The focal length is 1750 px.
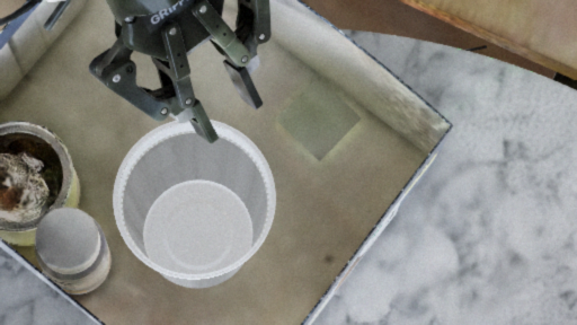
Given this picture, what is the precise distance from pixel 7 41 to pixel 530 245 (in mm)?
436

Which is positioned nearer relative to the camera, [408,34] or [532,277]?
[532,277]

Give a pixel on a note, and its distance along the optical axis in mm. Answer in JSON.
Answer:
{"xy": [322, 122], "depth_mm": 1395}

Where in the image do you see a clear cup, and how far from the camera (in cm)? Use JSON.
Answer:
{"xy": [172, 227], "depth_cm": 137.2}

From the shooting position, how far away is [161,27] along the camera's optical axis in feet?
3.742

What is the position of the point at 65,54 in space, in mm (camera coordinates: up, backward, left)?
(86, -1404, 178)

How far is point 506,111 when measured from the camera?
140.6 cm

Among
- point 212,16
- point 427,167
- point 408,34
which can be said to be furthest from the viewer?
point 408,34

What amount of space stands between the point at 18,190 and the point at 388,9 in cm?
95.2

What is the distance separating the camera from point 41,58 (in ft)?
4.601

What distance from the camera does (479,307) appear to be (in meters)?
1.369

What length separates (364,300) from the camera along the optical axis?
4.487 ft

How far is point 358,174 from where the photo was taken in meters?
1.388

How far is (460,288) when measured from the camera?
1.372m

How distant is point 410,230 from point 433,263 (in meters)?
0.031

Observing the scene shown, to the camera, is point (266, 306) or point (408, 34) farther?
point (408, 34)

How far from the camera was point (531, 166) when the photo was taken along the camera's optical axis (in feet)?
4.580

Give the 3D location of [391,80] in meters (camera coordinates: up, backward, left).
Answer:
(0.061, -1.302, -0.077)

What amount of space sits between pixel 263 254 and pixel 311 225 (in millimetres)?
45
